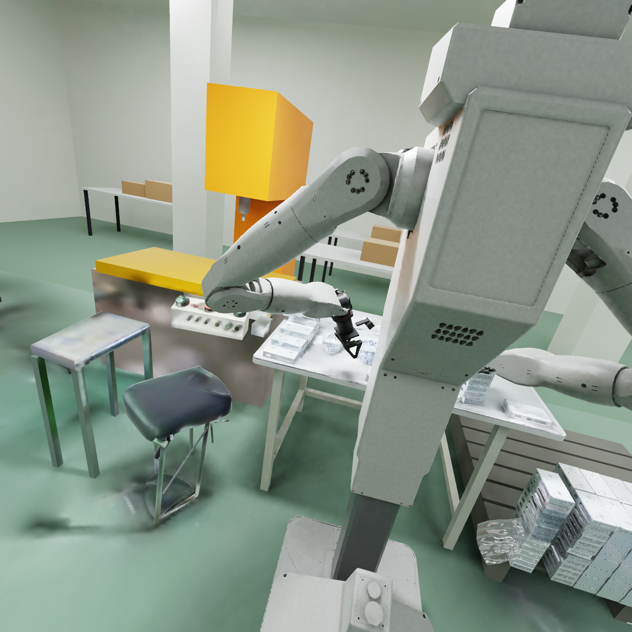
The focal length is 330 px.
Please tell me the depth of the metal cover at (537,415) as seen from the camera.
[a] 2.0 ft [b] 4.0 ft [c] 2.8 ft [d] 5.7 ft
[b] 4.0 ft
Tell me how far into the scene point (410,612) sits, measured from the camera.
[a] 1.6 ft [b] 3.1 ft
[b] 3.1 ft
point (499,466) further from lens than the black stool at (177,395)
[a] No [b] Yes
[b] Yes
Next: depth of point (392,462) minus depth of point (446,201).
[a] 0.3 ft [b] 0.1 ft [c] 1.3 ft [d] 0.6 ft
[c] 1.3 ft
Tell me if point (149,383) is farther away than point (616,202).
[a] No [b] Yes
[b] Yes
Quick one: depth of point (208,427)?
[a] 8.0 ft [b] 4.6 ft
[b] 4.6 ft
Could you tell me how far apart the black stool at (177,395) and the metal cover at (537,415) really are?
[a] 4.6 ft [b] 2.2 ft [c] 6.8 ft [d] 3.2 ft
[a] 4.6 ft
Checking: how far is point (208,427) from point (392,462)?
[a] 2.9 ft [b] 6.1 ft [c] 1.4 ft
[a] 2.9 ft
